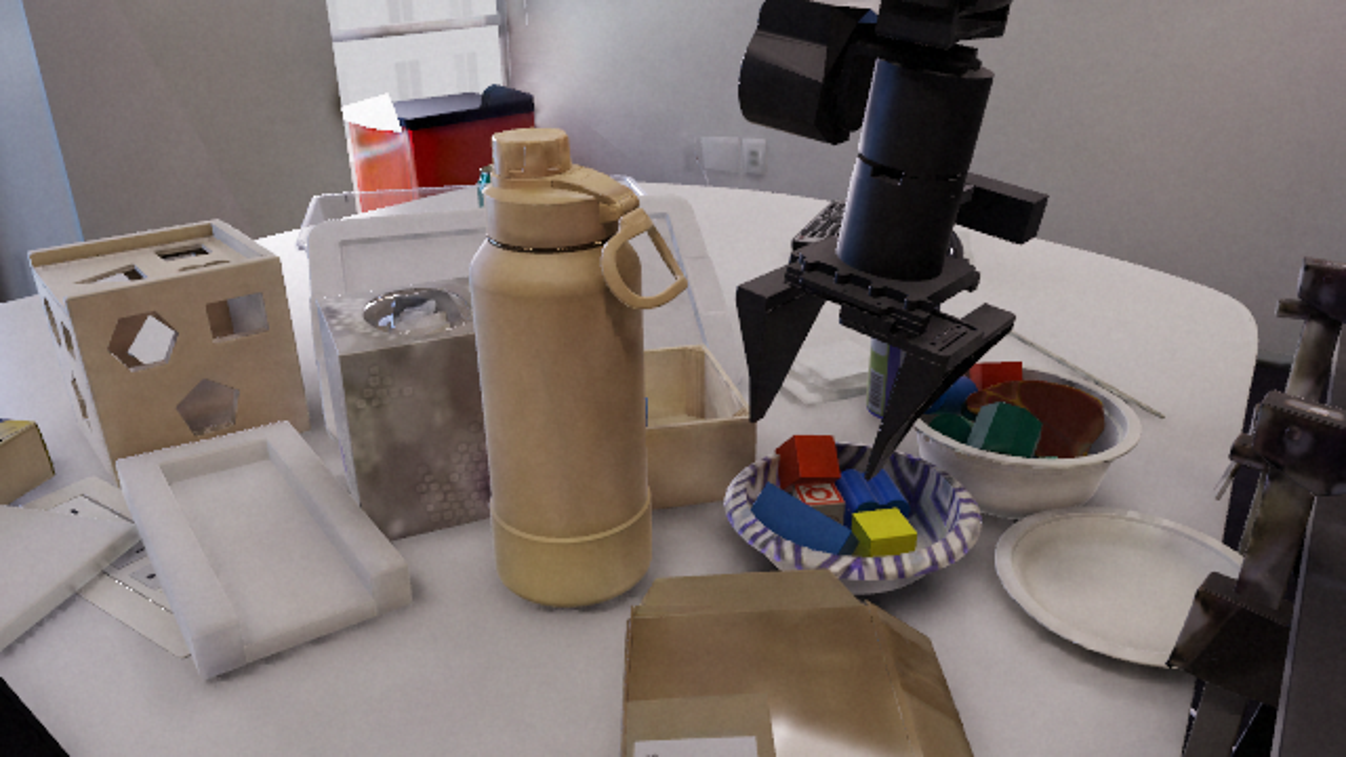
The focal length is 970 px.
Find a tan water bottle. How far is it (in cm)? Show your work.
Location: (541, 354)
Edges: (484, 424), (645, 410)
Size in the image = √((645 - 484)² + (424 - 410)²) = 162 px
True size ≈ 8.8 cm
Depth = focal length · true size / size in the image = 970 · 8.8 / 162 = 52.7 cm
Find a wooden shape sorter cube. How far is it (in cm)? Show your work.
Location: (137, 404)
Edges: (63, 372), (290, 306)
Size in the image = √((290 - 63)² + (372 - 306)²) = 236 px
True size ≈ 17.0 cm
Depth = focal length · true size / size in the image = 970 · 17.0 / 236 = 69.9 cm
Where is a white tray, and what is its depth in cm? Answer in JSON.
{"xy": [234, 594], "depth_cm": 54.6}
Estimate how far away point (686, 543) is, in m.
0.612
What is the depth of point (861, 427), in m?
0.754
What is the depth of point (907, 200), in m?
0.477
